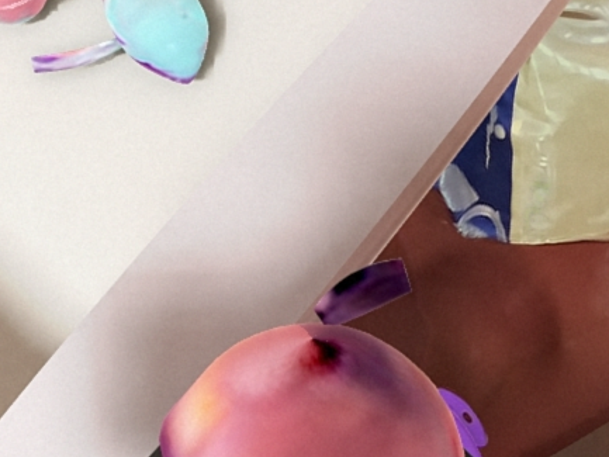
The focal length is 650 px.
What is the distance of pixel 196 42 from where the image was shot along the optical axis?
13.57 inches

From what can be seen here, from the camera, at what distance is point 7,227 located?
0.350 m

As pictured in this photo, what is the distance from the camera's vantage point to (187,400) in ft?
0.441

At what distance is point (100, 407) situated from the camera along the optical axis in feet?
0.661

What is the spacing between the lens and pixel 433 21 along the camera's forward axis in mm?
242

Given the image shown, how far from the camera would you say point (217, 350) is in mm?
211

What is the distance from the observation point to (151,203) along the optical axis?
1.207 feet

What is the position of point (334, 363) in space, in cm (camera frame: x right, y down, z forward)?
(0.6, 2.6, 12.1)

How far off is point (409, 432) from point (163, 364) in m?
0.111

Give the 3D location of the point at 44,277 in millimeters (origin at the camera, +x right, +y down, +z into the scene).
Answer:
(-149, 28, 351)

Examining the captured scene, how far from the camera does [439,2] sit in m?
0.244

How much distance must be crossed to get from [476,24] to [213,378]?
0.606 feet

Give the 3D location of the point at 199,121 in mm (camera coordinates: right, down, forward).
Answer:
(-63, -64, 379)

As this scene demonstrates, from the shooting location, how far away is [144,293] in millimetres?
209

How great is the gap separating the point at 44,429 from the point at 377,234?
0.134 metres
